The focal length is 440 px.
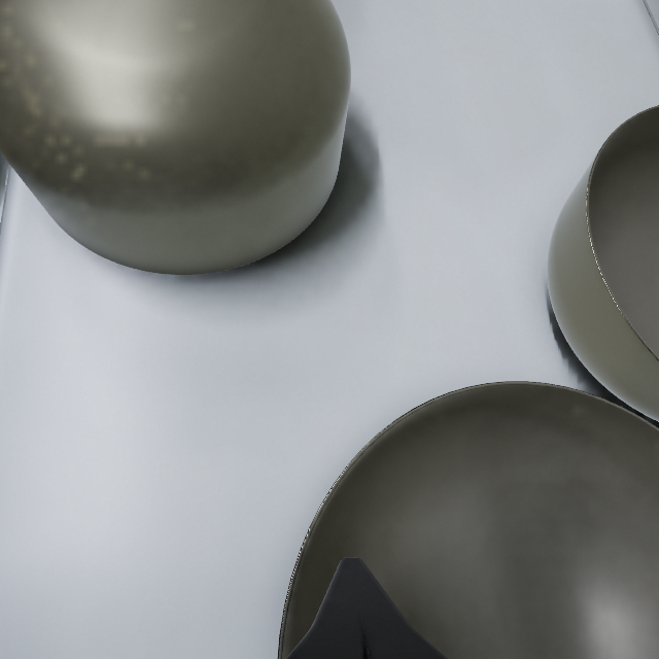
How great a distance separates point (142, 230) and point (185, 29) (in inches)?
2.30

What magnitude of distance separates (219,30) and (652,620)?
0.699ft

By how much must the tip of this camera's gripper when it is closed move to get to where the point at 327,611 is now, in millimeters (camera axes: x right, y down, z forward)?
(-5, -12, -29)

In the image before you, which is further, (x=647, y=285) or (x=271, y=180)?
(x=647, y=285)

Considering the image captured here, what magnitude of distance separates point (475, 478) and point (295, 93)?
134 mm

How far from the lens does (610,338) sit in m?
0.137

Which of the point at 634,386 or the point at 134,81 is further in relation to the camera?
the point at 634,386

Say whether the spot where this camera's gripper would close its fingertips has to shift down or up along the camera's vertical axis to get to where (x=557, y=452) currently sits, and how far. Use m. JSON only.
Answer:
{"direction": "up", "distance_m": 0.018}

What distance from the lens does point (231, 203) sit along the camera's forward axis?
136 mm

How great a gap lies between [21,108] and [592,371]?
19.6 cm

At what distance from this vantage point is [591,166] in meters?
0.146

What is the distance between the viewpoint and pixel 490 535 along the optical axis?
5.76 inches

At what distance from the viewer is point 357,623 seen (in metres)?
0.067

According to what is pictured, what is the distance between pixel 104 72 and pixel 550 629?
0.209m

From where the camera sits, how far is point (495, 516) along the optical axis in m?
0.147

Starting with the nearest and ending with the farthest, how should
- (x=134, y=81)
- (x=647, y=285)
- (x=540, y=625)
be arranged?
(x=134, y=81) → (x=540, y=625) → (x=647, y=285)

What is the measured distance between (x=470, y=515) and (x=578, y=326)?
7.3cm

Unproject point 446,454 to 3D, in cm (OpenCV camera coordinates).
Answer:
(3.7, 4.0, 14.2)

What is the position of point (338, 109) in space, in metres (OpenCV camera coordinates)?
(0.003, -0.073, 0.147)

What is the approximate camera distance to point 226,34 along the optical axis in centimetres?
12.6

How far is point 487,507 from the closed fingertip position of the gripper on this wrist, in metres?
0.067

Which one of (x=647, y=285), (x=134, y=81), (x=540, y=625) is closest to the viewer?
(x=134, y=81)

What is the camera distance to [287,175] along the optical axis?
0.141 metres

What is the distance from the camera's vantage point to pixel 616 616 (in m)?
0.135

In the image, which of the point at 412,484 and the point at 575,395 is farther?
the point at 412,484

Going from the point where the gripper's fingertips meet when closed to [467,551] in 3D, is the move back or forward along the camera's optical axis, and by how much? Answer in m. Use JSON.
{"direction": "forward", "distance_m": 0.045}

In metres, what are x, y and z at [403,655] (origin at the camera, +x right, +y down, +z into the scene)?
(0.010, 0.043, 0.058)
